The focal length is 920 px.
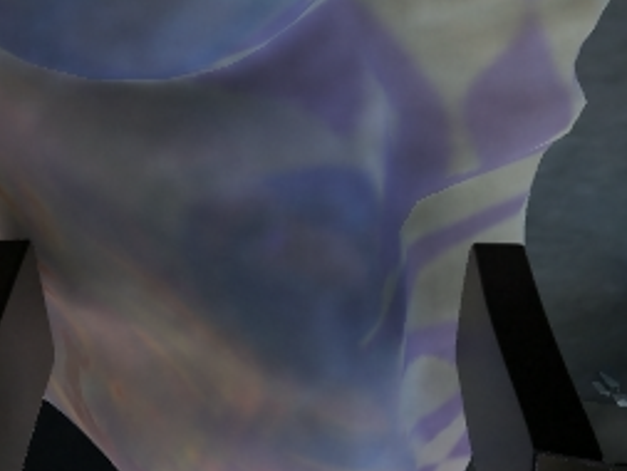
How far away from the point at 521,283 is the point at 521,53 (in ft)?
0.092

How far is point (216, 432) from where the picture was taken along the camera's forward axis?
0.456ft

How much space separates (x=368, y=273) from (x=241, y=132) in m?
0.024

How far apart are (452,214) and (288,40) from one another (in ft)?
0.158

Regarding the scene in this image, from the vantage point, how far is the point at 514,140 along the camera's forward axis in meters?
0.116

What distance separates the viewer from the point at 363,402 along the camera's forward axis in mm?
126

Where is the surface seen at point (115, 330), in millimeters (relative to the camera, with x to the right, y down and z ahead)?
(-30, 14, 139)

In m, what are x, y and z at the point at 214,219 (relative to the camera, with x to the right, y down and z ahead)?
(-0.010, -0.002, 0.095)

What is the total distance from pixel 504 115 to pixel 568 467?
0.049m

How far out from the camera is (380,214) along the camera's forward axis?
0.104 metres

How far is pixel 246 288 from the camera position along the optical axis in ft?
0.336

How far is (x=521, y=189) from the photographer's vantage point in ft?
0.445

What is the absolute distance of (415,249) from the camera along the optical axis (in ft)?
0.434

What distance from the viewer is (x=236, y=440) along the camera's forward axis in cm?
13.8

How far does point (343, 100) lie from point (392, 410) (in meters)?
0.056

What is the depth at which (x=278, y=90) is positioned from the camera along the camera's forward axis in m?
0.095

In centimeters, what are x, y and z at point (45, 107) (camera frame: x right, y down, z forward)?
(-2.7, -1.3, 9.1)
